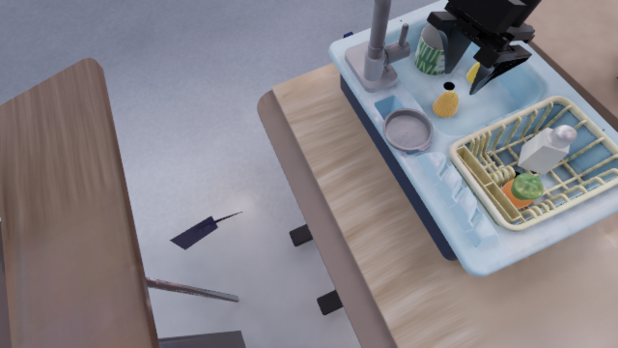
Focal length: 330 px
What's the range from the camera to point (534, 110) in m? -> Point (534, 110) is at a depth of 0.433 meters.
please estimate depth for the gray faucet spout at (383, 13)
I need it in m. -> The camera sees the gray faucet spout at (383, 13) at a depth of 0.370 meters.
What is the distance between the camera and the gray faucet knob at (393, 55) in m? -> The distance from the camera to the gray faucet knob at (393, 55) is 0.441 meters.
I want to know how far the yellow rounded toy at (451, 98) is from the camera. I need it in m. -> The photo places the yellow rounded toy at (451, 98) at a depth of 0.482 meters.
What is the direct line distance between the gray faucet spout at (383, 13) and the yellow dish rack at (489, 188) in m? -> The yellow dish rack at (489, 188) lies at a distance from the gray faucet spout at (383, 13) of about 0.254 meters.
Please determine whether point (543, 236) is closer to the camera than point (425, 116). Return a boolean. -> true
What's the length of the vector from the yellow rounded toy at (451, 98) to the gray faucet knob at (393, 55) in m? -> A straight line from the yellow rounded toy at (451, 98) to the gray faucet knob at (393, 55) would be 0.116 meters long.
